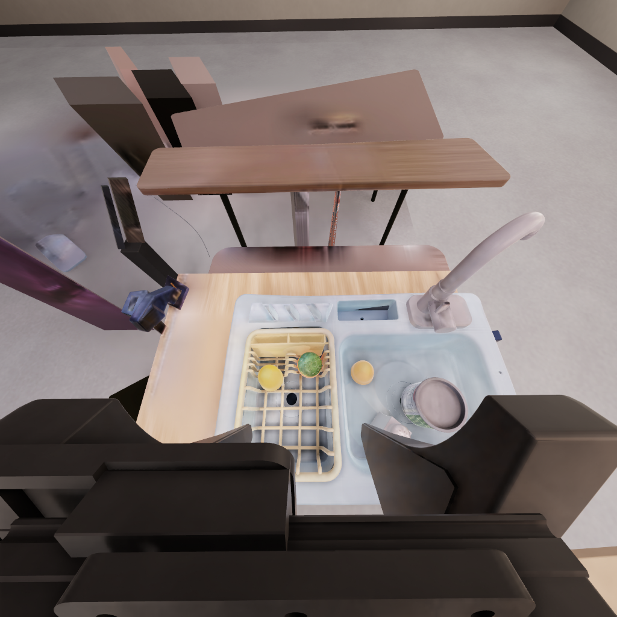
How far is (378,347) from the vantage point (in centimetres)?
36.4

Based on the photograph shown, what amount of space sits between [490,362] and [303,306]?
0.275m

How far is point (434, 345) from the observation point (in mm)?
362

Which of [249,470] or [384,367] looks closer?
[249,470]

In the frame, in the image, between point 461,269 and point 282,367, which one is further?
point 282,367

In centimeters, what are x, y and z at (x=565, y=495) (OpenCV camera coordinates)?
(5.3, 3.9, 4.5)

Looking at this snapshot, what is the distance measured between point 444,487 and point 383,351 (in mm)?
318

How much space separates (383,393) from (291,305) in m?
0.198

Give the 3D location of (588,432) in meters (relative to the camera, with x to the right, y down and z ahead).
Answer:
(0.051, 0.023, 0.040)

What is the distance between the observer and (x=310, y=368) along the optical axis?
0.294 metres

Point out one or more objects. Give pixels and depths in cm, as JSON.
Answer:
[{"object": "faucet spout", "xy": [461, 272], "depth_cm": 24.4}, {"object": "blue clamp", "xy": [140, 310], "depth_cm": 35.9}, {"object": "yellow dish rack", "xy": [302, 344], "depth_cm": 31.8}]

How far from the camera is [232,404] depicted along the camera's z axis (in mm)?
289

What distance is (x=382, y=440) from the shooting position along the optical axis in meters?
0.107

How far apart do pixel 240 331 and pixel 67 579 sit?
314 mm

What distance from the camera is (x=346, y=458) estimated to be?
0.263m

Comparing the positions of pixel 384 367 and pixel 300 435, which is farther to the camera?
pixel 384 367

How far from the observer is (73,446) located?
3.7 cm

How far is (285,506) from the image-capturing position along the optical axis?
0.030m
